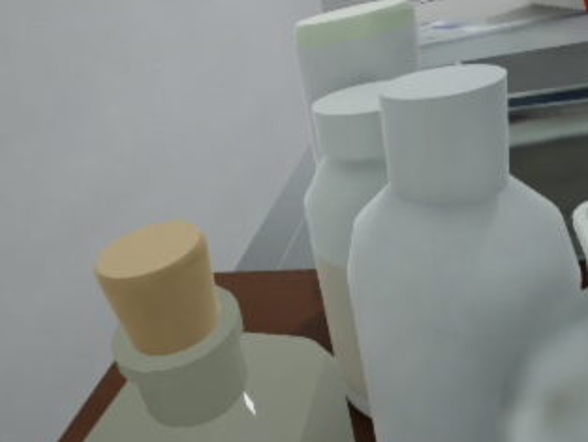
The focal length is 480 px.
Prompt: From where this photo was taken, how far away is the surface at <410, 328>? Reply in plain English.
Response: The surface at <410, 328> is at a depth of 12.8 cm.

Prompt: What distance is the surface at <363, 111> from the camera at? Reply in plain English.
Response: The photo places the surface at <363, 111> at a depth of 17.7 cm.

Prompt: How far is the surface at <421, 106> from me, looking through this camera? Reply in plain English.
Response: Seen from the camera, the surface at <421, 106> lies at a depth of 11.4 cm.

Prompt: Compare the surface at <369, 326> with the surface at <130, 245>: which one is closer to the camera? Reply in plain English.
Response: In the comparison between the surface at <369, 326> and the surface at <130, 245>, the closer to the camera is the surface at <130, 245>.

